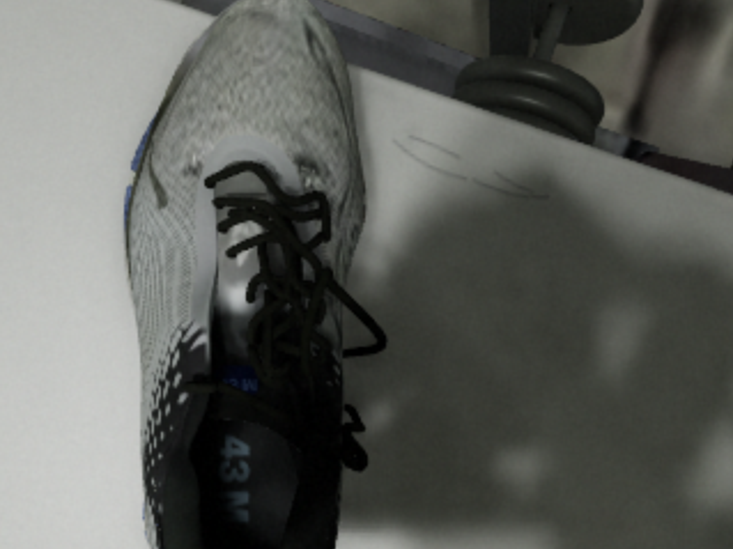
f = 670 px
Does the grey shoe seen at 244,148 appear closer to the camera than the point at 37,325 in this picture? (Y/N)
Y
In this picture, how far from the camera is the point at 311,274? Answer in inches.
10
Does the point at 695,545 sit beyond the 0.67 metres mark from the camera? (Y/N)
N
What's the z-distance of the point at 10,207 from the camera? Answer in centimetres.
31
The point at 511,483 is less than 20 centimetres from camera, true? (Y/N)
N
